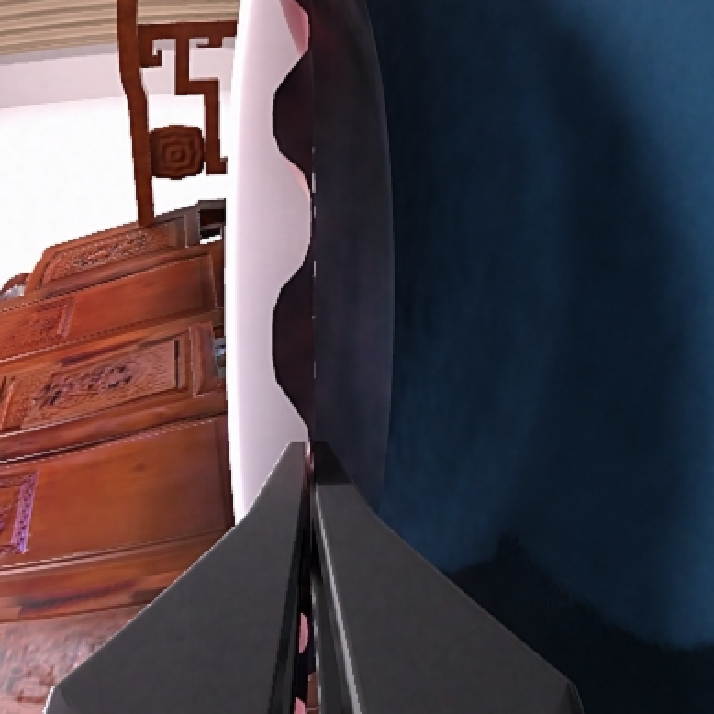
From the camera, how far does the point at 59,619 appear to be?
0.534 m

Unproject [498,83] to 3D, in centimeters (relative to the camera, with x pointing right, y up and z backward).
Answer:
(5.3, 9.7, -19.5)

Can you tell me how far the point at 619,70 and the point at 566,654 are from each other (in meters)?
0.179

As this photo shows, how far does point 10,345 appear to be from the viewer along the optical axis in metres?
0.955

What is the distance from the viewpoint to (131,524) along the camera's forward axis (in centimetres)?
63.8

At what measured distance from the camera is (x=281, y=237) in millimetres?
122

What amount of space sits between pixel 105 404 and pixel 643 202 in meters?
0.796

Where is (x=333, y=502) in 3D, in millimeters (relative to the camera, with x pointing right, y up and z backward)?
(-3, -21, -85)

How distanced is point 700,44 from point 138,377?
0.839 metres

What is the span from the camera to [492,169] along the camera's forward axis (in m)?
0.210

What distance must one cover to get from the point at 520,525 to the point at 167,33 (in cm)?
116.8

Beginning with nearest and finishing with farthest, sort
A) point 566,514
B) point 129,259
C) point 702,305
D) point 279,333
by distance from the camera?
point 279,333 < point 702,305 < point 566,514 < point 129,259

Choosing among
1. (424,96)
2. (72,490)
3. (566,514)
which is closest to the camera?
(566,514)

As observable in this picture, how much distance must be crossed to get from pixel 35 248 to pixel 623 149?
1.637 m

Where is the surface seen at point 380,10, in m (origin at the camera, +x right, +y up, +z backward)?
(0.018, 0.193, -0.295)

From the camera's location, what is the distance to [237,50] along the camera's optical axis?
0.489 feet

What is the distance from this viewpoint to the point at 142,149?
3.797ft

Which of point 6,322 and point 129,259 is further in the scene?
point 129,259

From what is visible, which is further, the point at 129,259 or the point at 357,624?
the point at 129,259

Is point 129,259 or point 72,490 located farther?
point 129,259

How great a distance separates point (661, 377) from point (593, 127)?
7.0 cm

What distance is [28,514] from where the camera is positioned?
25.80 inches

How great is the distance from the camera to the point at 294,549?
7.1 centimetres
